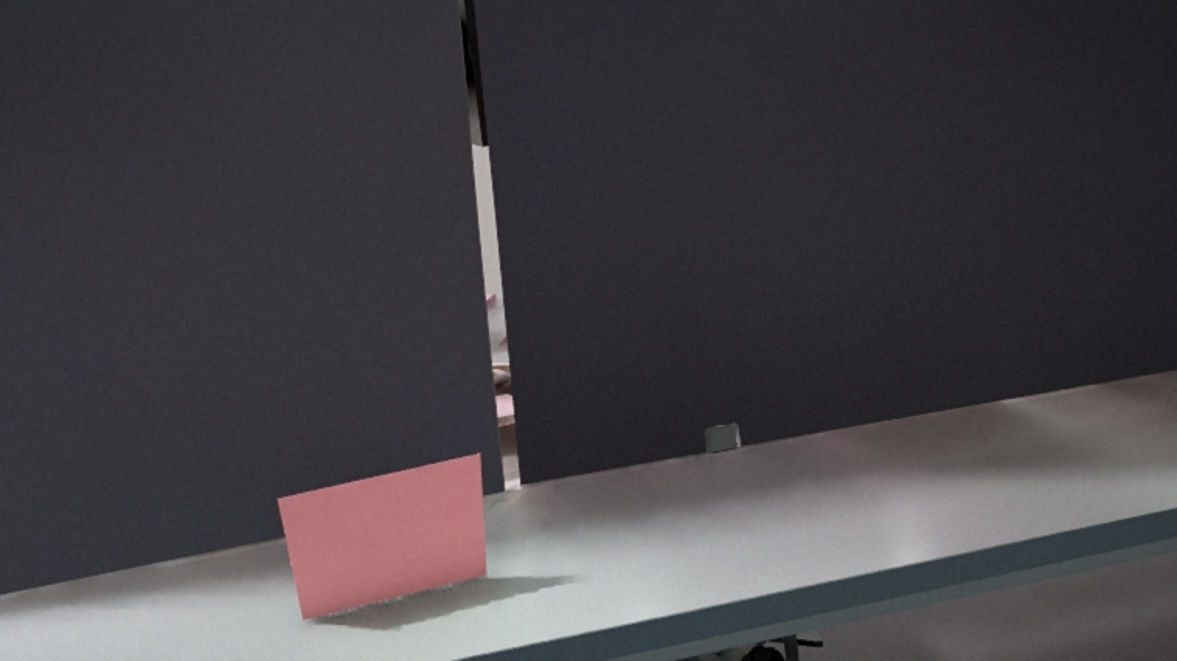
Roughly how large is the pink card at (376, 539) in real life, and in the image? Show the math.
Actual size ≈ 11.4 cm
Endpoints: (290, 559), (482, 516)
Size in pixels = √((482 − 290)² + (559 − 516)²) = 197 px
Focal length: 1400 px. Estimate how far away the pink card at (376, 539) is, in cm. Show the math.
Distance = focal length × actual size / size in pixels = 1400 × 11.4 / 197 = 81.0 cm
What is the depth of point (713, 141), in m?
1.015
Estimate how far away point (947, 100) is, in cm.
105.0
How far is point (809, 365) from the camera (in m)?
1.078
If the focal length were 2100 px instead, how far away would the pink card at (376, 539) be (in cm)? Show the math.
Distance = focal length × actual size / size in pixels = 2100 × 11.4 / 197 = 121.5 cm
